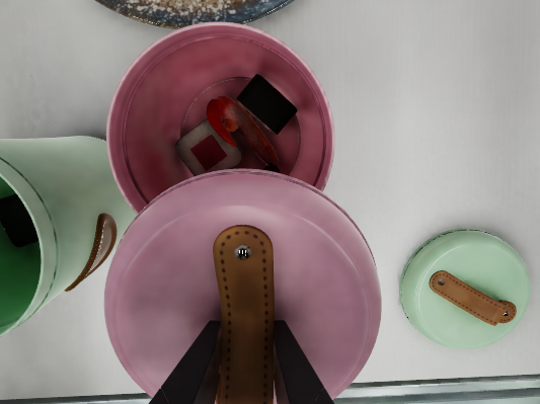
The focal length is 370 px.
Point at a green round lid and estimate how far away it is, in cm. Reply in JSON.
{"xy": [461, 280], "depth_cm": 31.9}
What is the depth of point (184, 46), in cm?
17.8
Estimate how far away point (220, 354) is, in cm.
13.4
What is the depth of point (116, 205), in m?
0.267
